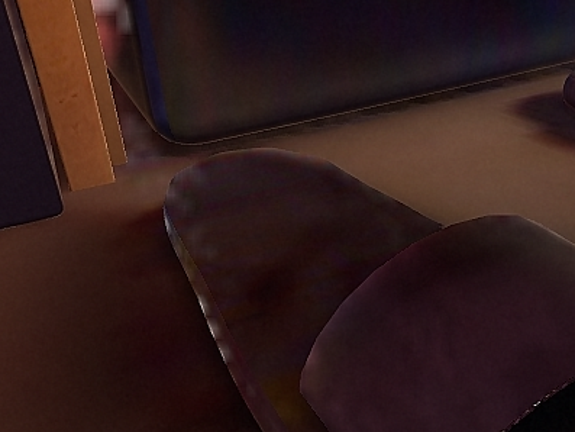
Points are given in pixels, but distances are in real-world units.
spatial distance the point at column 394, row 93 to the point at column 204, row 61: 13.3 cm
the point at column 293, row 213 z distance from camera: 23.6 cm
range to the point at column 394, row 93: 38.8 cm
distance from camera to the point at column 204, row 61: 32.6 cm
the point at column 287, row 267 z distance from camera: 20.0 cm
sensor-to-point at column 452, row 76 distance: 40.2 cm
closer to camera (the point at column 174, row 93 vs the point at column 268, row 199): the point at column 268, row 199
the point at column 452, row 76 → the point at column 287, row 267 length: 25.8 cm
